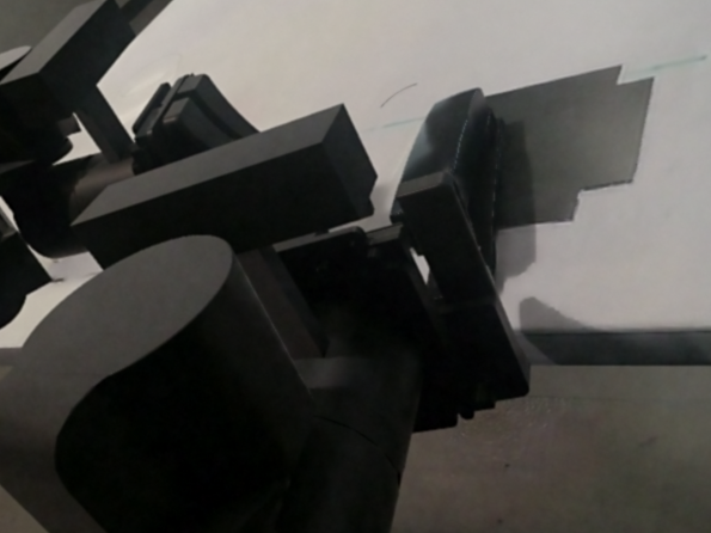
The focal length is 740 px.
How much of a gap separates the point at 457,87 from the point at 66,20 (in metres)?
0.294

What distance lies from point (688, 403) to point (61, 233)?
99.3cm

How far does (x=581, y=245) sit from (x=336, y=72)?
40.1 centimetres

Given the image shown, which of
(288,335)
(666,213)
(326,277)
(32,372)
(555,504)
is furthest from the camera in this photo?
(555,504)

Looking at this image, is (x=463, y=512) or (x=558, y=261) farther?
(x=463, y=512)

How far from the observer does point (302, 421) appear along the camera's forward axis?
0.608ft

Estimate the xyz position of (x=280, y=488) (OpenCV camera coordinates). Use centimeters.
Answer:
(-1.8, 5.3, 17.6)

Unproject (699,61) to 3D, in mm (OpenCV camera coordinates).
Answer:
(216, -129, 461)

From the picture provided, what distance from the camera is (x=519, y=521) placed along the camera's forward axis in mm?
1111

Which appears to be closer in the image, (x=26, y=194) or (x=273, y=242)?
(x=273, y=242)

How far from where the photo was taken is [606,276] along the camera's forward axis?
368 millimetres

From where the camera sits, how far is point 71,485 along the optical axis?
0.145 m

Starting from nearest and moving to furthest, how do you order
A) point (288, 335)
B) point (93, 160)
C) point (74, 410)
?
1. point (74, 410)
2. point (288, 335)
3. point (93, 160)

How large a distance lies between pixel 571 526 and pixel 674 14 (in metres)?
0.793

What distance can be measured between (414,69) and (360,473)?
494 millimetres

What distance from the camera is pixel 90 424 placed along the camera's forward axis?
14.9 cm

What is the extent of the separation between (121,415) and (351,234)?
120mm

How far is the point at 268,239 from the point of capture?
0.715 feet

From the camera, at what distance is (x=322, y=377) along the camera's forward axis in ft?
0.774

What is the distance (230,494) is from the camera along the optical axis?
173mm

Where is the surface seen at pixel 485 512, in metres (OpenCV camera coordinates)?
(0.207, 0.391, 1.150)

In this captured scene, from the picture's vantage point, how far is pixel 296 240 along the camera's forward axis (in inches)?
10.68

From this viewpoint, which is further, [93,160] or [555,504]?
[555,504]
